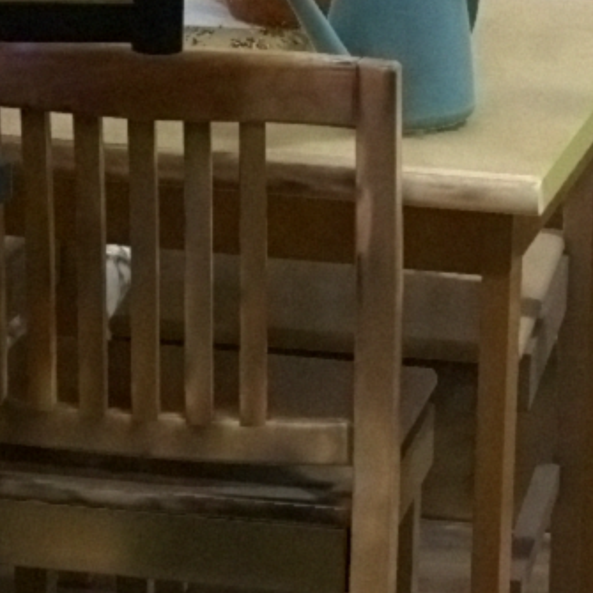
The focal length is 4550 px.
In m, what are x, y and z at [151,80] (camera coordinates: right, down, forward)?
(-0.119, -0.177, 3.730)

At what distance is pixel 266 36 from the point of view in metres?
4.286

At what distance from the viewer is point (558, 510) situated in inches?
190.60

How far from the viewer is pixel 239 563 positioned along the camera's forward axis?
12.812 ft

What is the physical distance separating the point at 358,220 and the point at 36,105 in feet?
0.930

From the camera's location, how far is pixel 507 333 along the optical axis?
3.861 m

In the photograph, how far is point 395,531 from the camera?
3886mm

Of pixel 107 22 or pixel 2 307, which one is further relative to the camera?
pixel 2 307

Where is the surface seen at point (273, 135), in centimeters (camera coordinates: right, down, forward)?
(-2.0, -13.8, 390.7)

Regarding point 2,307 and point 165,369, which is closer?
point 2,307

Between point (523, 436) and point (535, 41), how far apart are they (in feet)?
3.176

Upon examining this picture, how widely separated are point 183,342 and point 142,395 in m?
0.592

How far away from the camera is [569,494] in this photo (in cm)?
483.2

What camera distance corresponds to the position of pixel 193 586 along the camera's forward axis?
498.8cm

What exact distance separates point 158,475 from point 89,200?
0.935ft

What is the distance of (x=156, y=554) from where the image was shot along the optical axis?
12.852 feet

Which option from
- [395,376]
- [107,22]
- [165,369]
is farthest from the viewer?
[165,369]
